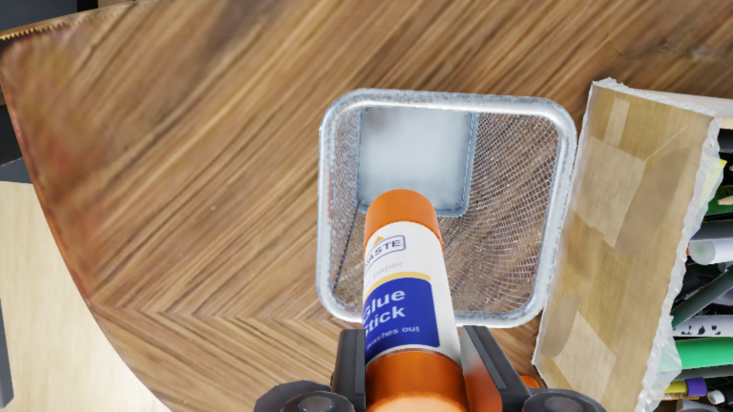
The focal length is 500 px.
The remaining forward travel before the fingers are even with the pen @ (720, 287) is 15 cm.
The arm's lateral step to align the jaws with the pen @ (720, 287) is 18 cm right.
